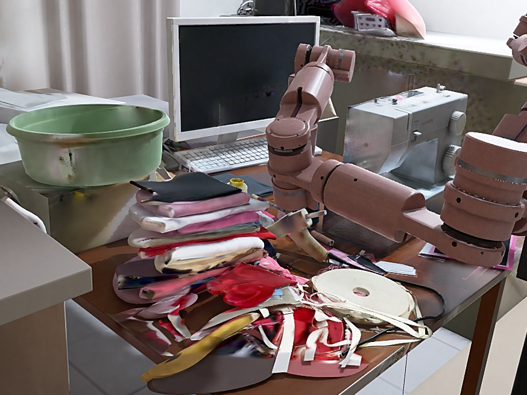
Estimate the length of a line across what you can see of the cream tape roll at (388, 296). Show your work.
True span ~ 19.2 cm
Edge pixels: (313, 285), (419, 311)
Apparent span = sqrt((419 - 313)**2 + (311 - 285)**2) = 109 px
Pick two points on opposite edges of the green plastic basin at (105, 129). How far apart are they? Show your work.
True span ~ 26.8 cm
Edge pixels: (18, 148), (162, 141)
Apparent span = sqrt((162 - 18)**2 + (148 - 141)**2) = 144 px
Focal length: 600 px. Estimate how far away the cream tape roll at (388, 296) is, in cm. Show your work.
Distance from the camera = focal length * true span / apparent span = 600 * 19.2 / 109 = 105.7 cm
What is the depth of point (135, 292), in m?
1.02
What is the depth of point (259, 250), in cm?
113.8
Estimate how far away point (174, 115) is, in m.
1.59
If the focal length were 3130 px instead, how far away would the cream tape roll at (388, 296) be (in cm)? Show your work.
Distance from the camera = focal length * true span / apparent span = 3130 * 19.2 / 109 = 551.3 cm
